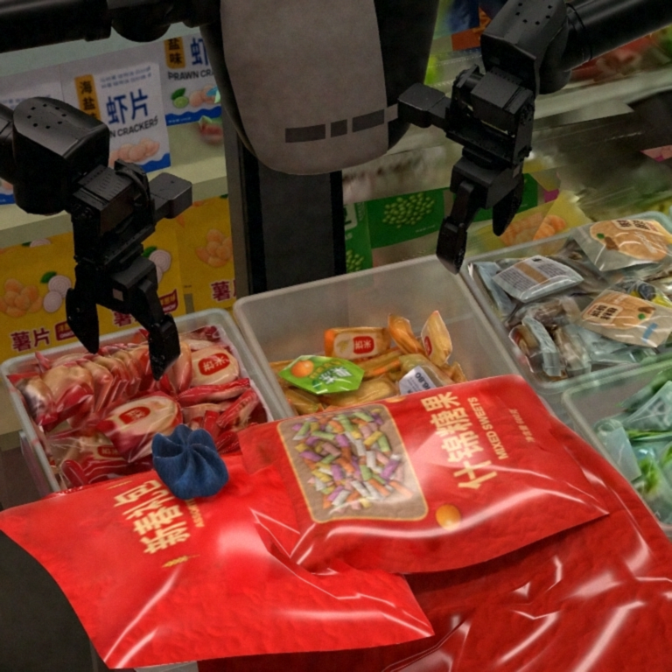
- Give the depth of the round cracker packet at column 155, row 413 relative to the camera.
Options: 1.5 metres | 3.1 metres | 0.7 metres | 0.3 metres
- 3.1 metres
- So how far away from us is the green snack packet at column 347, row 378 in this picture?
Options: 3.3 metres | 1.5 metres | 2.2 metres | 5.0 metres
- 3.3 metres
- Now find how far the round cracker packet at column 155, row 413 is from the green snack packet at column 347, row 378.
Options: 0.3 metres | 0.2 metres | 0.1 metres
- 0.3 metres
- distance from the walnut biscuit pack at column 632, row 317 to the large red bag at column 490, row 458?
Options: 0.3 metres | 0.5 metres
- 0.3 metres
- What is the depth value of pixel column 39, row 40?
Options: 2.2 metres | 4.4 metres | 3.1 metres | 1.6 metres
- 3.1 metres
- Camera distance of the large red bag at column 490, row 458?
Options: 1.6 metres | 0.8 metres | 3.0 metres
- 3.0 metres
